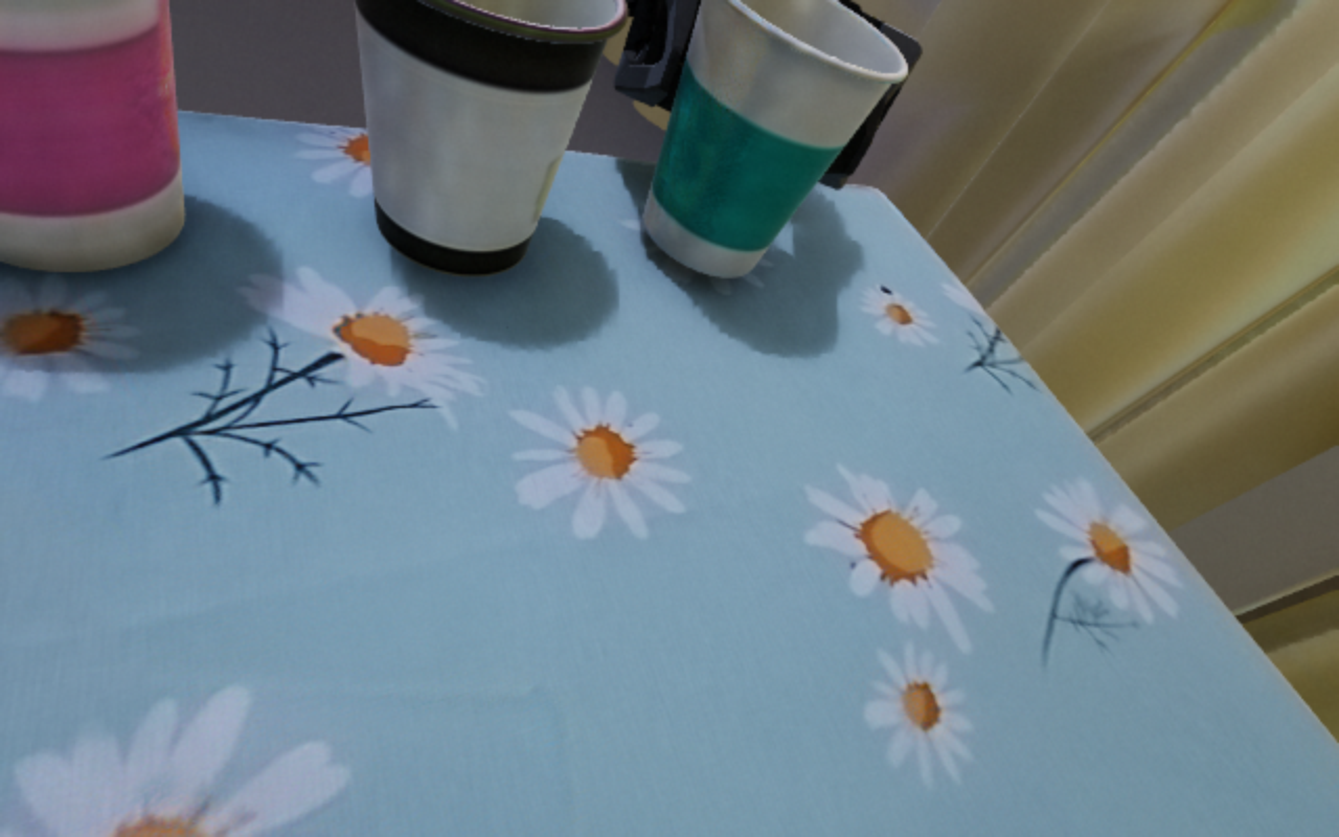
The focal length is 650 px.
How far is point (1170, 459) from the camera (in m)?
0.63
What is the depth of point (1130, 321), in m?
0.68
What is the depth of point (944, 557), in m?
0.23
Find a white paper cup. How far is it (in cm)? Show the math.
Pixel: (743, 189)
Opposite edges: (682, 70), (819, 179)
Size in the image = sqrt((819 - 682)^2 + (179 - 70)^2) = 175 px
True size ≈ 6.2 cm
Distance = focal length * true size / size in the image = 650 * 6.2 / 175 = 23.0 cm
